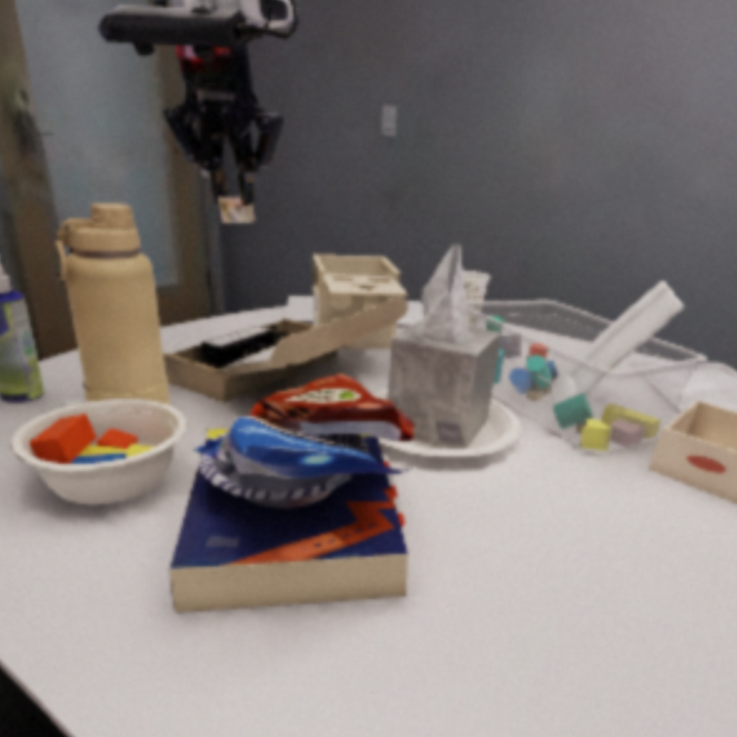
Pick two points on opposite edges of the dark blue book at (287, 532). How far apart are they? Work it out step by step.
Physical size ≈ 18.6 cm
Edge pixels: (178, 540), (403, 525)
Size in pixels = √((403 − 178)² + (540 − 525)²) = 225 px
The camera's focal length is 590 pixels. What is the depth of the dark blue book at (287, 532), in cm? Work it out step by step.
Depth = focal length × physical size ÷ size in pixels = 590 × 18.6 ÷ 225 = 48.8 cm
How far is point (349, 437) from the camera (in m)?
0.590
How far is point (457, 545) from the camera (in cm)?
58.0
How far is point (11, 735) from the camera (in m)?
1.164
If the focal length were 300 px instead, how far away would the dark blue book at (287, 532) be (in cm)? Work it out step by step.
Depth = focal length × physical size ÷ size in pixels = 300 × 18.6 ÷ 225 = 24.8 cm
